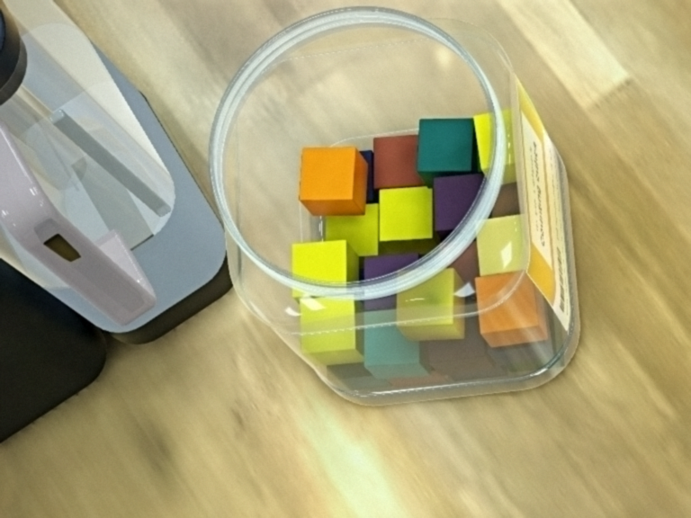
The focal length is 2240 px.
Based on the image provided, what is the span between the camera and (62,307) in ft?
3.40

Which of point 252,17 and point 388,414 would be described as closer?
point 388,414

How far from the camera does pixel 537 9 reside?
42.62 inches

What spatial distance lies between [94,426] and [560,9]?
0.30m

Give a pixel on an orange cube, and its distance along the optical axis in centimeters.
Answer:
(325, 192), 102.4 centimeters

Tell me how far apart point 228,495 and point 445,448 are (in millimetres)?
106

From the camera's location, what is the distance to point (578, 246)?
104.5cm

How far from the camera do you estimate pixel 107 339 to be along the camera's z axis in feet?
3.58

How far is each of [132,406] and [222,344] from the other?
0.05m

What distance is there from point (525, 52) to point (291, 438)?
0.710 feet

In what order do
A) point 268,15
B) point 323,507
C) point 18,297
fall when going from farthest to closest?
point 268,15 > point 323,507 > point 18,297

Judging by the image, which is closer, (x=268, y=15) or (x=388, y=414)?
(x=388, y=414)

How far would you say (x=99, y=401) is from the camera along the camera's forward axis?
108.2 cm

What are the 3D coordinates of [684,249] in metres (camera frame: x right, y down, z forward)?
(0.156, -0.004, 1.033)

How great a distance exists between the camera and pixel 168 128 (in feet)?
3.62

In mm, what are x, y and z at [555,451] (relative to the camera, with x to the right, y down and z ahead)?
(96, 88, 1021)

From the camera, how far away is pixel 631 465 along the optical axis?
3.318ft

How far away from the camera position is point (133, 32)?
113.2cm
